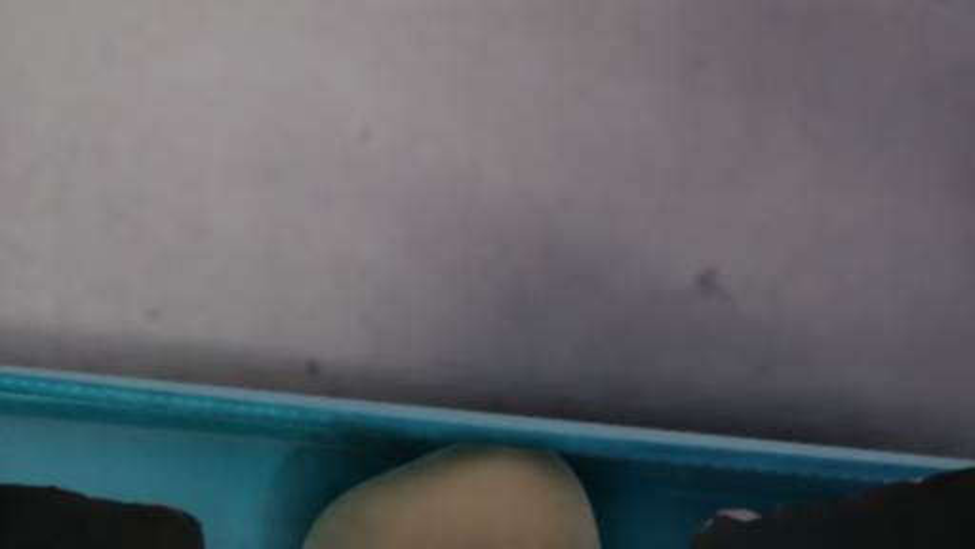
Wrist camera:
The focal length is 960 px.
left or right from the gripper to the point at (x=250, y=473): left
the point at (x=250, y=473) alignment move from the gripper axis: 2.4 centimetres left, 1.3 centimetres down
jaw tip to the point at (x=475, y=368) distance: 3.1 centimetres
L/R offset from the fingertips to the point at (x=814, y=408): 4.3 centimetres right
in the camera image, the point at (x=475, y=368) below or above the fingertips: above
